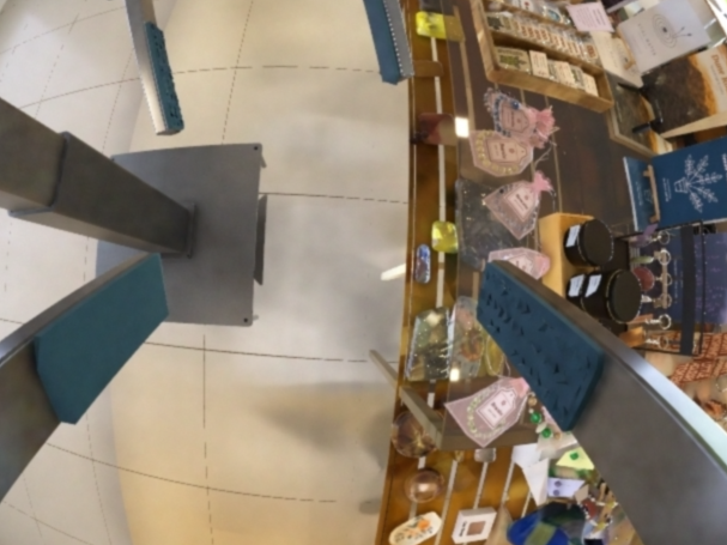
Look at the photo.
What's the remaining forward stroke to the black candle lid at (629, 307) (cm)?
19.9
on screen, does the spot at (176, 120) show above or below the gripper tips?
above
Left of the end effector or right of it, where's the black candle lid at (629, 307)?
right
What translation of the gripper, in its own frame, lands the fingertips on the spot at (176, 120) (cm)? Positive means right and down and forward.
[-6.4, -5.6, 5.7]
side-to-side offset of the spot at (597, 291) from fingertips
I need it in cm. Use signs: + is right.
33.2
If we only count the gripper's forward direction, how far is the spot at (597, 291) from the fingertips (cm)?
22.5
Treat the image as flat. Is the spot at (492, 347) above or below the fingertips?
below
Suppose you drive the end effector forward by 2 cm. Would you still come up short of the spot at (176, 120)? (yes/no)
yes
